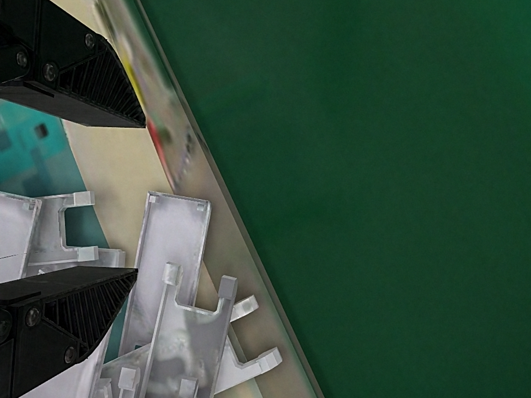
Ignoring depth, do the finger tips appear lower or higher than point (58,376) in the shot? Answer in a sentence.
In the shot, the finger tips appear higher than point (58,376).
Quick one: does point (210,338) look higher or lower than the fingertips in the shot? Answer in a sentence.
In the shot, point (210,338) appears lower than the fingertips.
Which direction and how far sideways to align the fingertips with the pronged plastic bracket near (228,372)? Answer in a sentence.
The arm's lateral step to align the jaws with the pronged plastic bracket near (228,372) is 3.4 centimeters right.
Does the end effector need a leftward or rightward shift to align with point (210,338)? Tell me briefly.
To reach point (210,338), the hand has to go right.
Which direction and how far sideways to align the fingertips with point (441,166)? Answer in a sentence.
The sideways correction needed to align the end effector with point (441,166) is 15.1 centimeters right.
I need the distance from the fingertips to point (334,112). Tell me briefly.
The distance from the fingertips to point (334,112) is 14.1 centimeters.
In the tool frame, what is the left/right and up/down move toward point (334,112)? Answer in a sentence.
It's 8.9 centimeters right and 5.3 centimeters up in the gripper's frame.
